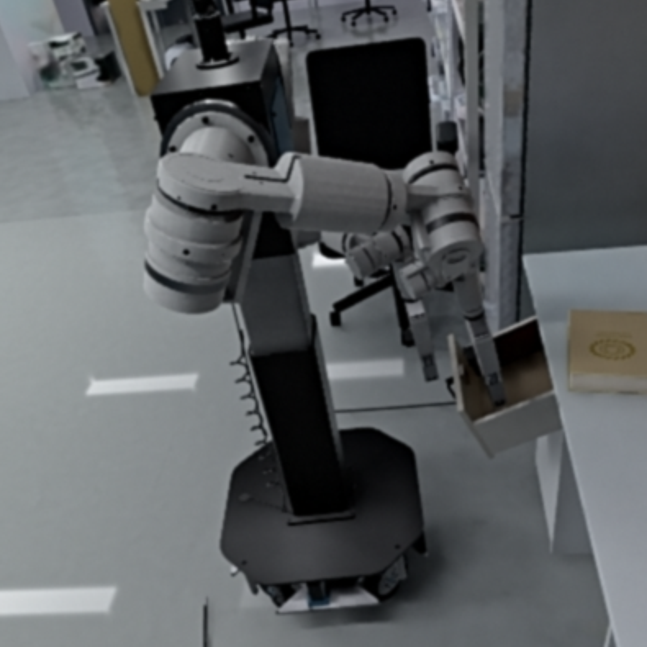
The straight-line distance between the tan hardcover book at <600, 362> and pixel <169, 583> is 1.4 m.
Measured in 3D, the distance from pixel <349, 480> to pixel <400, 644> is 0.4 m.
Comparing the tan hardcover book at <600, 362> with pixel <470, 76>, the object at greater depth is pixel <470, 76>.
From the lens, pixel <349, 257> is about 1.4 m away.
Between pixel <349, 480> and pixel <77, 552>, the one that comes first in depth is pixel <349, 480>.
